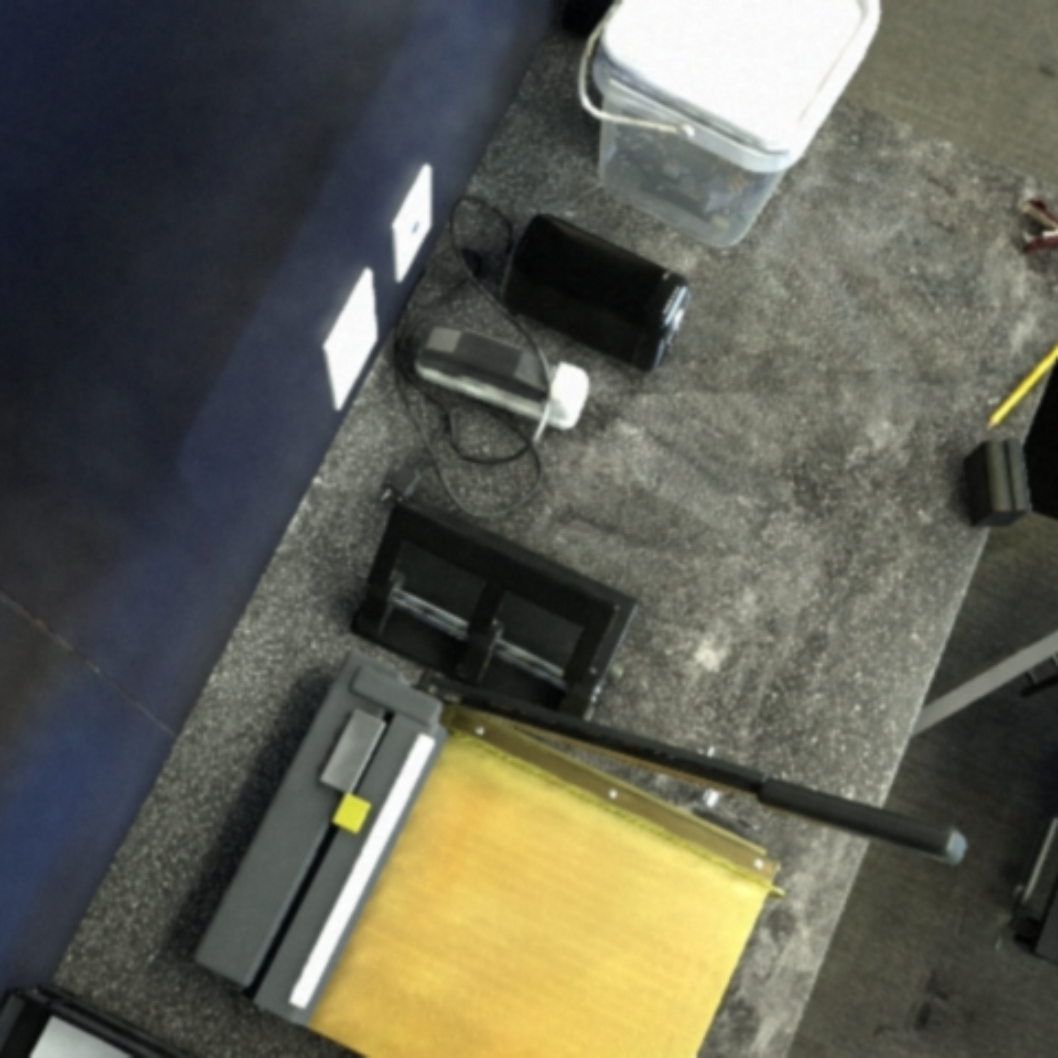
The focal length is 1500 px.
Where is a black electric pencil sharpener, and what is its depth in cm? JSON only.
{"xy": [545, 270], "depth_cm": 141.3}
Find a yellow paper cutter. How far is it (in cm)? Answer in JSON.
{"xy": [395, 948], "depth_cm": 128.9}
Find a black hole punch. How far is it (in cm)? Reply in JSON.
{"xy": [444, 567], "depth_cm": 141.5}
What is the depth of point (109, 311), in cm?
80.0
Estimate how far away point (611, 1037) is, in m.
1.274
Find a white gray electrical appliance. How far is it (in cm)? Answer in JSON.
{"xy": [474, 369], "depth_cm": 141.9}
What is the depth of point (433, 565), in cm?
141.5
